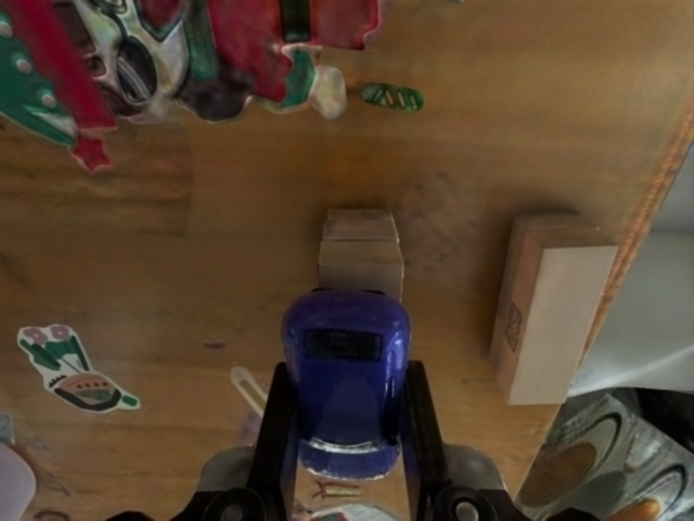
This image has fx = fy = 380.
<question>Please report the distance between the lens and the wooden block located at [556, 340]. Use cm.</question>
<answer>14.1 cm</answer>
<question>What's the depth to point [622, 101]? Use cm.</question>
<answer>12.8 cm</answer>
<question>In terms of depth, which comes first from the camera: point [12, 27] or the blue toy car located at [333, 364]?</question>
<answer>the blue toy car located at [333, 364]</answer>
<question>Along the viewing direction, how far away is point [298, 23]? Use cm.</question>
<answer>11.6 cm</answer>
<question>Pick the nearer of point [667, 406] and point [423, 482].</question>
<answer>point [423, 482]</answer>
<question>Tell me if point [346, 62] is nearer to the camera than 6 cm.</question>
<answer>no</answer>
